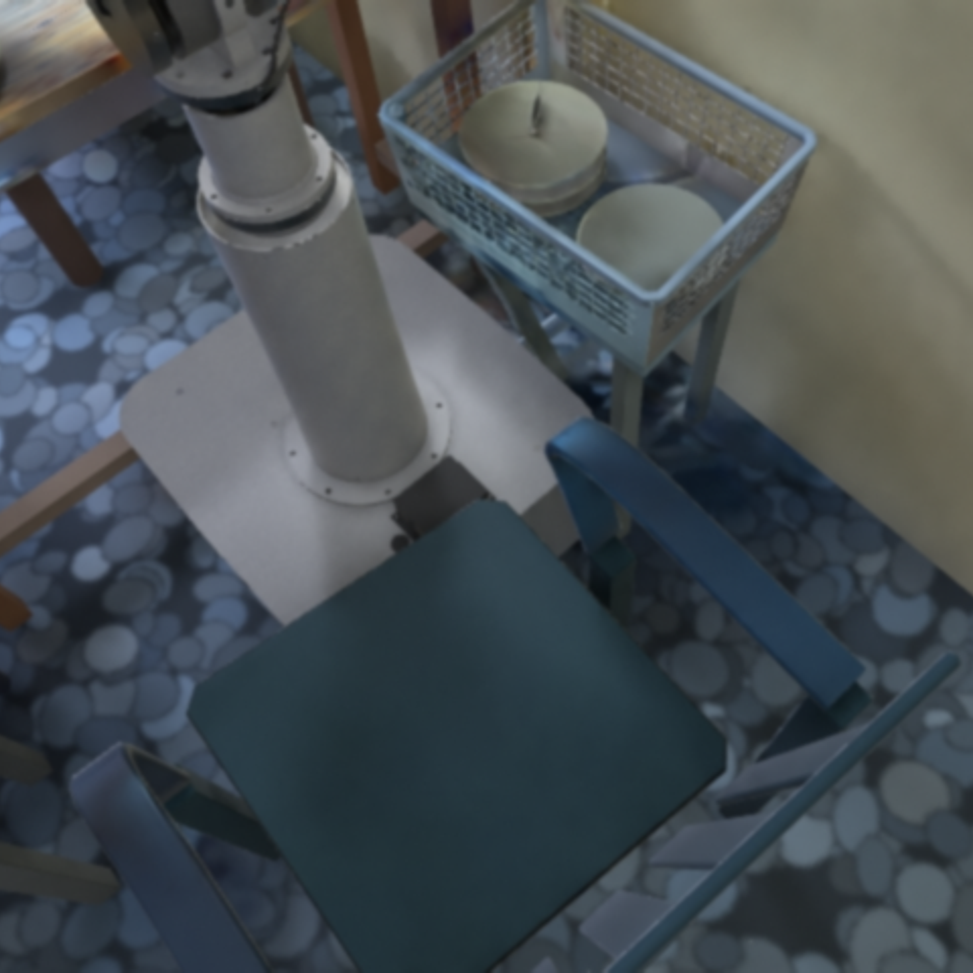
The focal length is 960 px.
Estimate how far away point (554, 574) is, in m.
1.194
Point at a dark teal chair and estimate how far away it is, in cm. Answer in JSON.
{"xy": [410, 828], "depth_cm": 105.9}
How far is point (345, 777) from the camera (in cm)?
108.6
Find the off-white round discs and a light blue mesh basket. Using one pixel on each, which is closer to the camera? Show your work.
Off-white round discs: at (521, 153), depth ≈ 132.1 cm
Light blue mesh basket: at (742, 211), depth ≈ 115.9 cm
Comparison: 115.9 < 132.1
Answer: light blue mesh basket
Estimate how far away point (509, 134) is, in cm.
133.7
